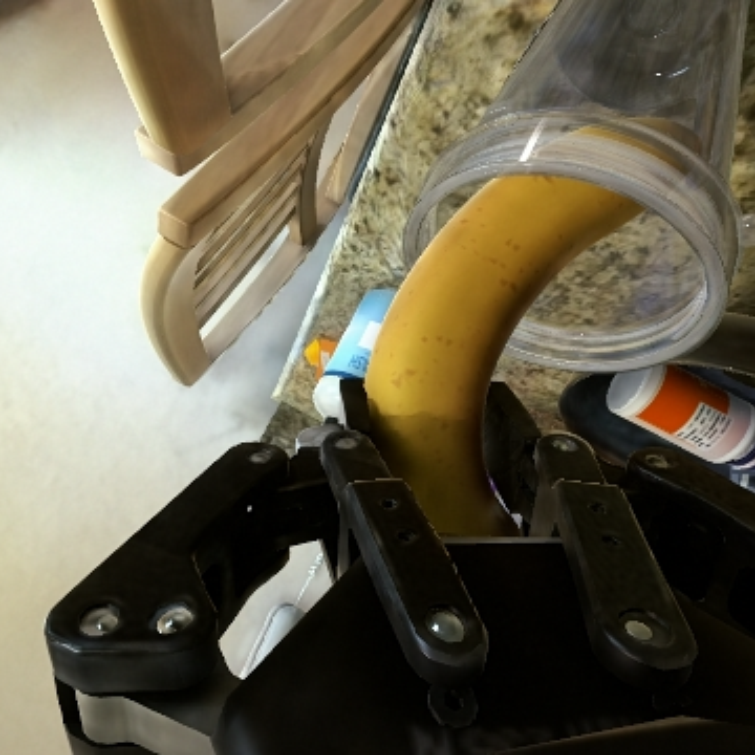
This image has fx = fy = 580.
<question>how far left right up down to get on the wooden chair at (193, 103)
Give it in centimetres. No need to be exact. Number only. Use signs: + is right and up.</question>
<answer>[-11, 9]</answer>
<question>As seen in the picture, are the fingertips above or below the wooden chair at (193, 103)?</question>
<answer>below</answer>
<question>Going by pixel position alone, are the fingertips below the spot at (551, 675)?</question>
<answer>no</answer>
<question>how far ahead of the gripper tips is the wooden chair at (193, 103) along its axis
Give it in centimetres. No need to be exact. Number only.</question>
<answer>24</answer>
